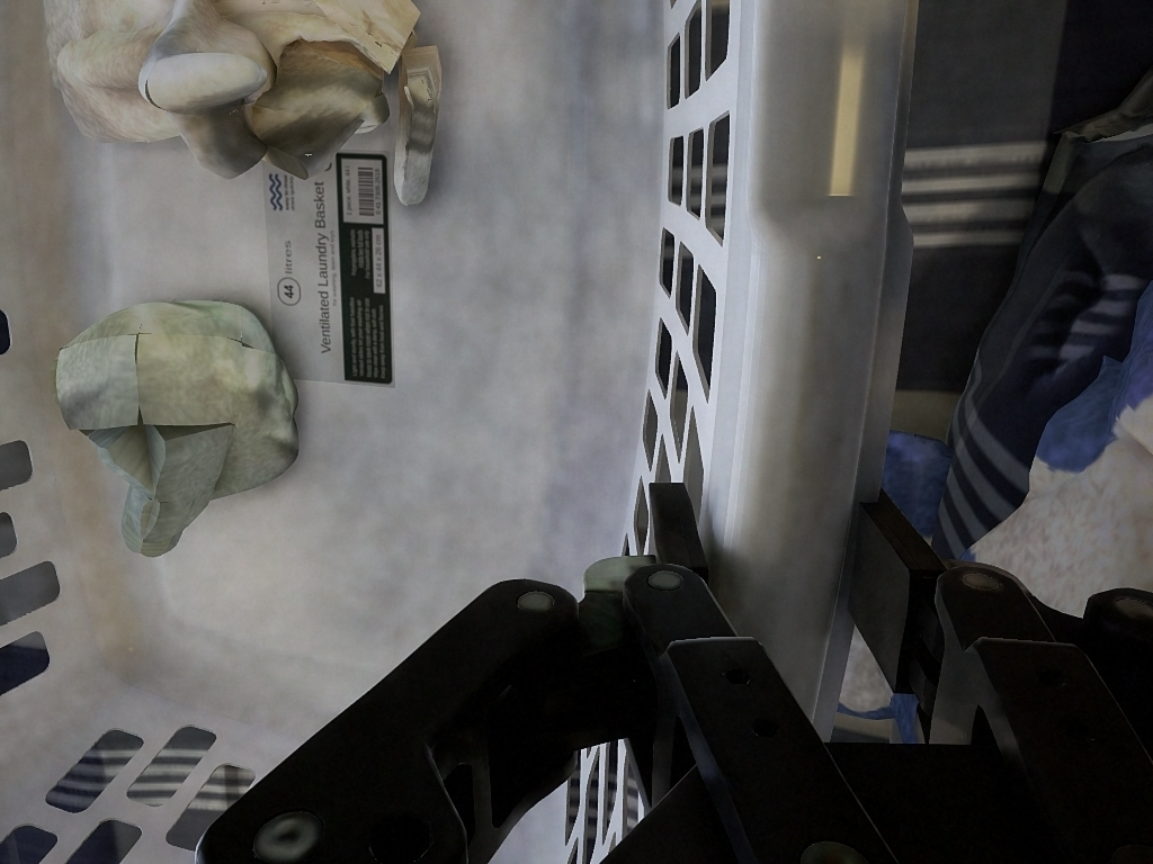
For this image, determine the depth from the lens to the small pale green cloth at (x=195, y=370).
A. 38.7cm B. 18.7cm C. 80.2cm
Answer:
A
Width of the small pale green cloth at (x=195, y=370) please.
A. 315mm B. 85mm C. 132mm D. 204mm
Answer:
B
